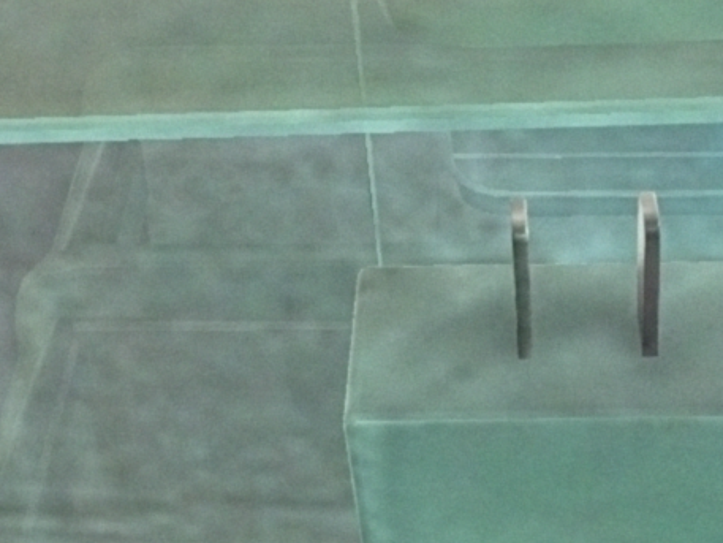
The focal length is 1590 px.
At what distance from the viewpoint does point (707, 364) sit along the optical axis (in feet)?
0.51

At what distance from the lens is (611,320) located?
6.36 inches

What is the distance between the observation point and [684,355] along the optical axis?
15.7 centimetres

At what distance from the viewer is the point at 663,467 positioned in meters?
0.15

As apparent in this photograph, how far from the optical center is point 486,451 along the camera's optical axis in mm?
154

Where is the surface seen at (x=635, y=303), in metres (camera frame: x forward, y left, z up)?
(0.163, -0.028, -0.003)

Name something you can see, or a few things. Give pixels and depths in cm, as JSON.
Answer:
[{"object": "white charger plug", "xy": [673, 431], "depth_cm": 15.1}]

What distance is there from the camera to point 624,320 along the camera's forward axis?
6.36 inches

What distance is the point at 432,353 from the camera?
0.16m

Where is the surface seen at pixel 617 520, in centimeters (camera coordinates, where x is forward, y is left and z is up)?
(15.9, -2.6, -2.5)

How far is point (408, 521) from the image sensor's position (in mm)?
161
